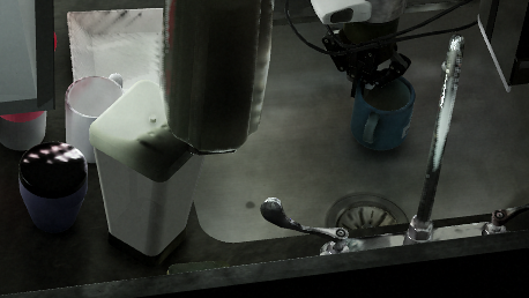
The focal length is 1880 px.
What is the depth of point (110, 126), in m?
2.224
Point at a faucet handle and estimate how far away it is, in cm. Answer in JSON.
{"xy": [338, 235], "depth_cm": 232.2}
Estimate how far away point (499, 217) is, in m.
2.349
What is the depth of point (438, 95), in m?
2.786
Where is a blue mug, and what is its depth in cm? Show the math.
Position in the image: (394, 102)
Edges: (353, 107), (411, 117)
Apparent size = √((411 - 353)² + (117 - 107)²) = 59 px
True size ≈ 8.2 cm
Distance from the camera = focal length × true size / apparent size = 1880 × 8.2 / 59 = 261.3 cm
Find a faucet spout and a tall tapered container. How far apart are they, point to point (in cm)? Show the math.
Faucet spout: at (448, 97), depth ≈ 218.8 cm
Tall tapered container: at (147, 195), depth ≈ 224.3 cm
Offset across the image ≈ 36.8 cm
Depth offset = 224.3 - 218.8 = 5.5 cm
Total distance = √(offset across the image² + depth offset²) = √(36.8² + 5.5²) = 37.2 cm
